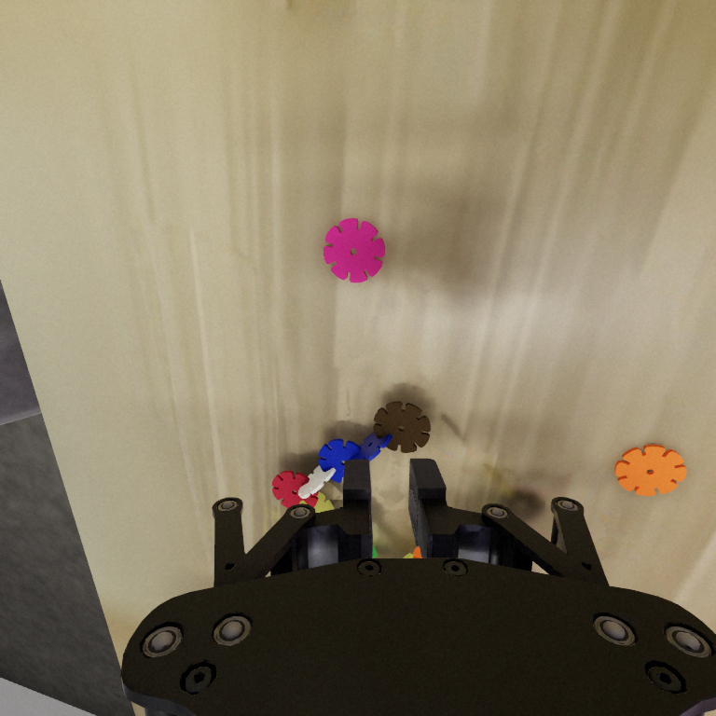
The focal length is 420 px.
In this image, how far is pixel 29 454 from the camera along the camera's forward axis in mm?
1615

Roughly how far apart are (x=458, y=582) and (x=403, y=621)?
0.045 feet

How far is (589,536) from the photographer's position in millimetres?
94

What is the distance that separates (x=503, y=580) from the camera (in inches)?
2.99

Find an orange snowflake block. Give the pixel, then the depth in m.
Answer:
(665,464), 0.220 m

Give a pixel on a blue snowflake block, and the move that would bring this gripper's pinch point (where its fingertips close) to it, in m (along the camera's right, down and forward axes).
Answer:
[329, 455], offset (-0.027, 0.019, 0.123)

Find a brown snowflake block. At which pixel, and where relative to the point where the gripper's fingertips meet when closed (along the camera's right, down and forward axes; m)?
[406,441], offset (0.018, 0.006, 0.104)

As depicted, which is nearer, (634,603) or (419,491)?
(634,603)

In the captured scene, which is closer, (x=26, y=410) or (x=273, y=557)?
(x=273, y=557)

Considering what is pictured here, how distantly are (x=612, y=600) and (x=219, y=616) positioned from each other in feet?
0.216

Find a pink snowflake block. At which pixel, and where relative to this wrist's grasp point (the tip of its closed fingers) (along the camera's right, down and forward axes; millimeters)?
(351, 225), offset (-13, -107, 77)

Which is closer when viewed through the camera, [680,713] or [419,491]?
[680,713]

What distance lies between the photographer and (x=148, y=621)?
0.067 metres

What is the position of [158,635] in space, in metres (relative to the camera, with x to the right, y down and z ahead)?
(-0.031, 0.043, 0.064)

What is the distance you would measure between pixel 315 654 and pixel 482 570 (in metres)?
0.034

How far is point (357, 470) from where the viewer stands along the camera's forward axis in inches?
4.86

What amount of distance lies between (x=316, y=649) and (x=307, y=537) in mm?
40

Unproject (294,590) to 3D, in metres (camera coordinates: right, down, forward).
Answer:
(-0.011, 0.041, 0.073)

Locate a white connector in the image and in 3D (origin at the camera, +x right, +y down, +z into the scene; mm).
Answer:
(314, 478), at (-28, 77, 266)

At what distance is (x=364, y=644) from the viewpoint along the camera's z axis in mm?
63

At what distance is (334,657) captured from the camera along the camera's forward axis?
2.40 inches

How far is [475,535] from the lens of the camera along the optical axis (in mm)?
103
